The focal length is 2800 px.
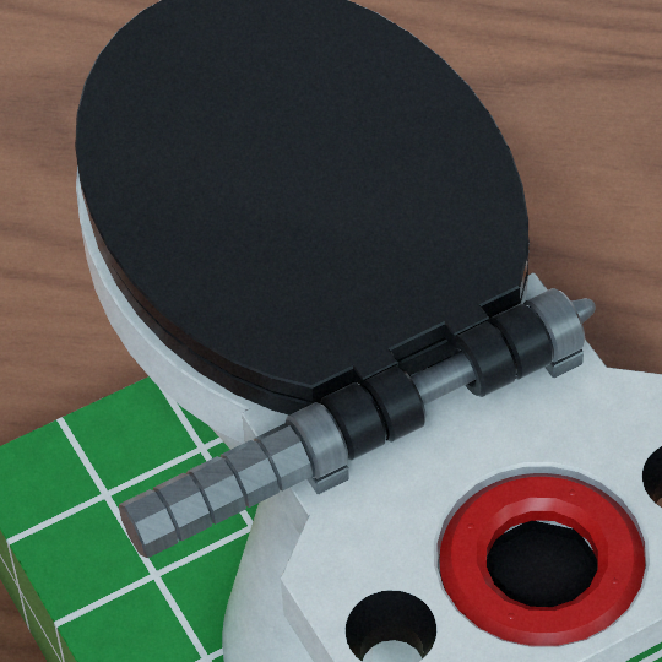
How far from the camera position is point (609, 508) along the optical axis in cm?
52.1

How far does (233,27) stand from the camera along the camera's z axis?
577 mm

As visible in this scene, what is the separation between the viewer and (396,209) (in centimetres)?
54.7

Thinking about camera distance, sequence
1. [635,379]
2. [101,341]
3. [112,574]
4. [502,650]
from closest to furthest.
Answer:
[502,650]
[635,379]
[112,574]
[101,341]

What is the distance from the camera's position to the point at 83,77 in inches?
31.89

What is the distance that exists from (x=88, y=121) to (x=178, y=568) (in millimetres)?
140

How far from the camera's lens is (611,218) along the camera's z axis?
2.534ft

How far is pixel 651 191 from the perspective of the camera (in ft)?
2.551

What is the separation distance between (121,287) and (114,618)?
0.423 ft

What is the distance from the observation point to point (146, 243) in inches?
21.44

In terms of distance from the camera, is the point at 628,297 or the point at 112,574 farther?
the point at 628,297

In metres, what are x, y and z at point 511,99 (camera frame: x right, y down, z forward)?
(0.052, -0.066, 0.799)

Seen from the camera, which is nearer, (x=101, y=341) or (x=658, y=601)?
(x=658, y=601)

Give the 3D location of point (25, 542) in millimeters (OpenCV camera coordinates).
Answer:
(-72, 50, 668)

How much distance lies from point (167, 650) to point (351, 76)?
15.5 centimetres

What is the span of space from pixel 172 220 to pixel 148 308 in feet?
0.065

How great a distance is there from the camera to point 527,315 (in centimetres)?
53.0
